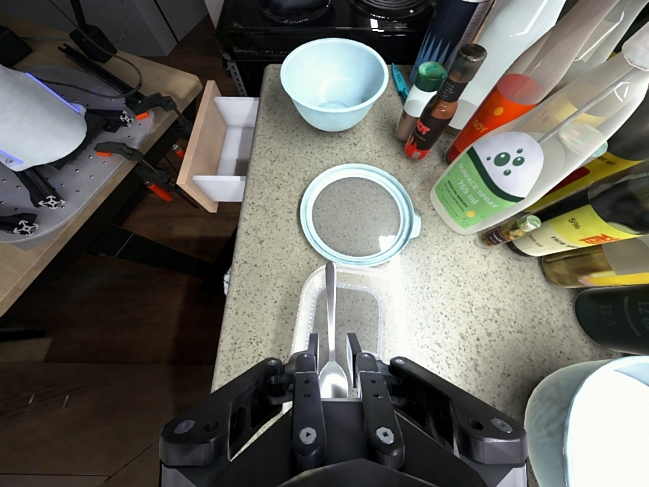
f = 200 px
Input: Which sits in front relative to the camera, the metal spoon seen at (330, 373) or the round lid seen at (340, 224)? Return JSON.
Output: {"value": "metal spoon"}
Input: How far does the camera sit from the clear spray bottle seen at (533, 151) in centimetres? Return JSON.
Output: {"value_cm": 19.6}
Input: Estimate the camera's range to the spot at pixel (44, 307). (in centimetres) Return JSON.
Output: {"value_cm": 111.2}
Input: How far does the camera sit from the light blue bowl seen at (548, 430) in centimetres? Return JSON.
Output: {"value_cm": 18.5}
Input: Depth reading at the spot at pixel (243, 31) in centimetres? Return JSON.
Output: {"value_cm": 41.3}
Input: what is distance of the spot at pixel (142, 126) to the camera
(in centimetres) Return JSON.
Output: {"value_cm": 46.7}
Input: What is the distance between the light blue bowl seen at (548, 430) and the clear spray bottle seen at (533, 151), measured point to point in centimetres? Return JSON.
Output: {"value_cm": 26.9}
